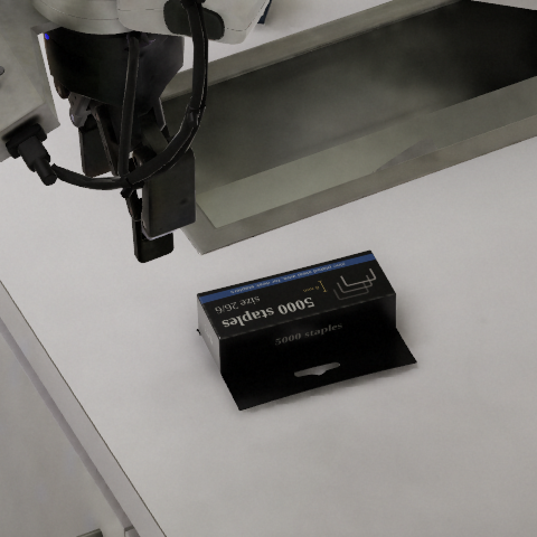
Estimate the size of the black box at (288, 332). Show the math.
True size ≈ 11.3 cm
Endpoints: (210, 354), (396, 304)
Apparent size = √((396 − 210)² + (354 − 304)²) = 193 px
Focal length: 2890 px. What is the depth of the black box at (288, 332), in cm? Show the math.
Depth = focal length × true size ÷ apparent size = 2890 × 11.3 ÷ 193 = 169.2 cm
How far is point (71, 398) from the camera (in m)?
1.687
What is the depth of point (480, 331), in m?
1.696
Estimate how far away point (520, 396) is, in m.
1.656
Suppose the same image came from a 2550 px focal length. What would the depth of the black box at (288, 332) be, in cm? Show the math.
Depth = focal length × true size ÷ apparent size = 2550 × 11.3 ÷ 193 = 149.3 cm
